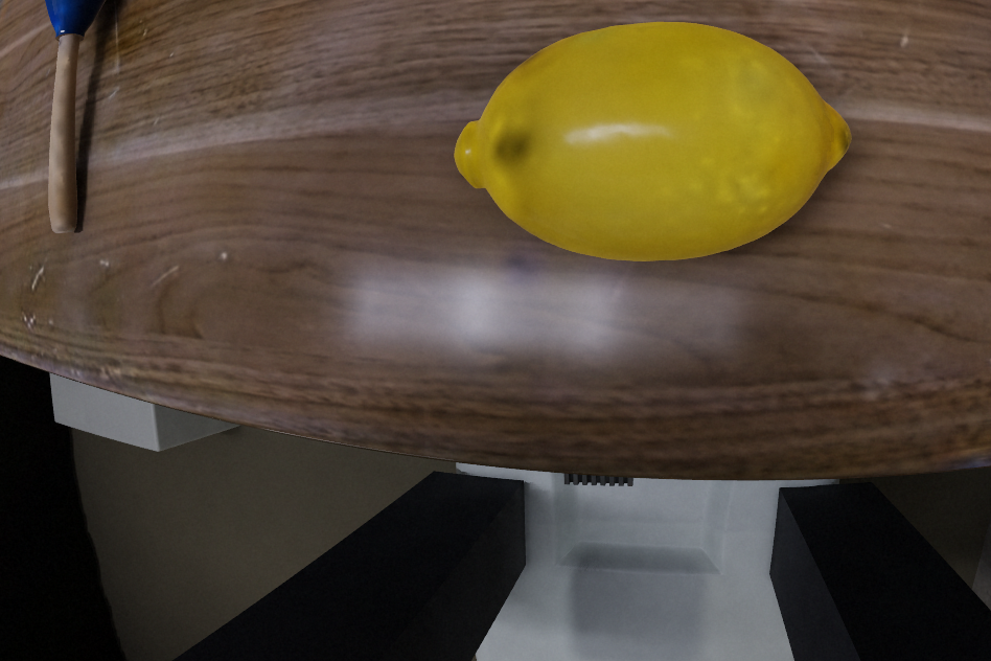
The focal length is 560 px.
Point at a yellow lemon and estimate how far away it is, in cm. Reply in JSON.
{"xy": [722, 126], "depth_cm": 10.4}
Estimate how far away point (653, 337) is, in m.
0.161
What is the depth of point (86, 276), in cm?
20.8
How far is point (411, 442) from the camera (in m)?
0.174
